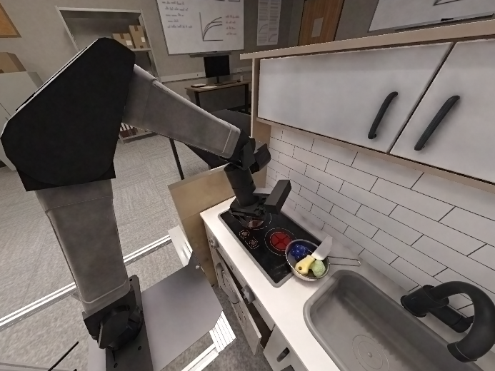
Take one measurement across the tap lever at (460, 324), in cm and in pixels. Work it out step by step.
Physical size ≈ 3.6 cm
Edge pixels: (454, 330), (470, 316)
Apparent size = √((470 − 454)² + (330 − 316)²) = 21 px
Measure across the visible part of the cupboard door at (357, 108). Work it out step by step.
Physical size ≈ 13.9 cm
Edge pixels: (353, 50), (361, 145)
Apparent size = √((361 − 353)² + (145 − 50)²) = 95 px
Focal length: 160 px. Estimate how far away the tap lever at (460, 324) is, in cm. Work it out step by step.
Distance from the camera = focal length × physical size ÷ apparent size = 160 × 3.6 ÷ 21 = 27.4 cm
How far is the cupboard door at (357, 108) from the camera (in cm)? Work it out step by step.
Distance from the camera = focal length × physical size ÷ apparent size = 160 × 13.9 ÷ 95 = 23.4 cm
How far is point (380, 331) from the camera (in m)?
0.35
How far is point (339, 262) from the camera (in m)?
0.41
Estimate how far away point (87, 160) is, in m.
0.14
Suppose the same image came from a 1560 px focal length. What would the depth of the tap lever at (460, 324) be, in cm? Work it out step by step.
Distance from the camera = focal length × physical size ÷ apparent size = 1560 × 3.6 ÷ 21 = 267.4 cm
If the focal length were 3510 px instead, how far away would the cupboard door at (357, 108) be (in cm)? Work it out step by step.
Distance from the camera = focal length × physical size ÷ apparent size = 3510 × 13.9 ÷ 95 = 513.6 cm
